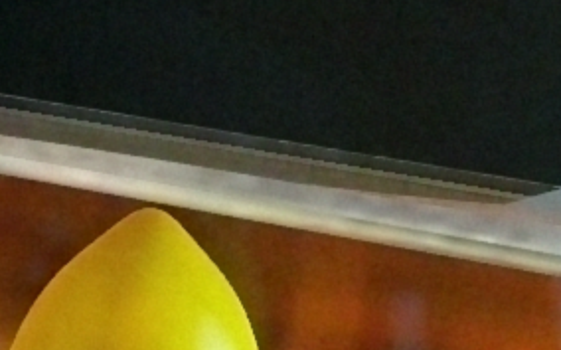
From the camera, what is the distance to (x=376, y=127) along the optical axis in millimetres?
56

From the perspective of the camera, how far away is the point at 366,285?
104mm

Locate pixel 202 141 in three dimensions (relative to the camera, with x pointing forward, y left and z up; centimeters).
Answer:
(5.8, 0.9, 0.4)

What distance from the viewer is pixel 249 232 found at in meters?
0.103

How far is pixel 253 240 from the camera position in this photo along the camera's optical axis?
0.103 meters

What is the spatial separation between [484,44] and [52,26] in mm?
45

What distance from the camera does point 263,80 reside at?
0.182 ft

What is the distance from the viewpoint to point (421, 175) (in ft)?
0.196

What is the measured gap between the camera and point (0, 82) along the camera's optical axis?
54 millimetres

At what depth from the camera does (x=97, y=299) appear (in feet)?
0.229

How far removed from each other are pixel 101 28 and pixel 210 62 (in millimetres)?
12

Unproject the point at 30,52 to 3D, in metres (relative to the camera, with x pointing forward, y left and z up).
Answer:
(0.054, 0.027, 0.013)

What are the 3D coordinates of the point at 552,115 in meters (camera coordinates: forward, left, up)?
(0.057, -0.026, 0.006)

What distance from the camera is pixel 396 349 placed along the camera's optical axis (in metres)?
0.105
